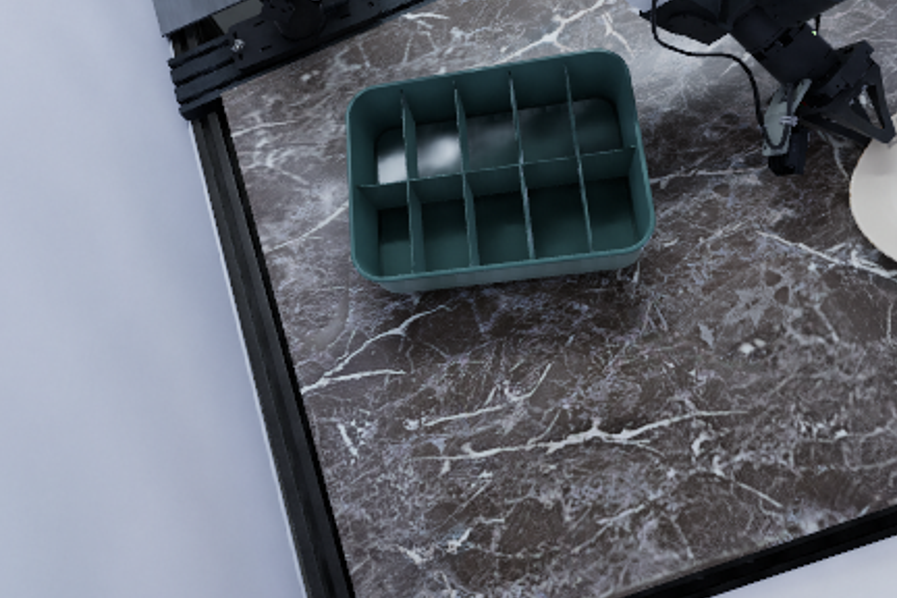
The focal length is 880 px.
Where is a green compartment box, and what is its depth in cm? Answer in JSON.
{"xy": [563, 154], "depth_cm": 99.0}
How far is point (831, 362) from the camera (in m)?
0.849
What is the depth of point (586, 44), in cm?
103.4
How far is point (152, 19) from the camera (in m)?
1.191
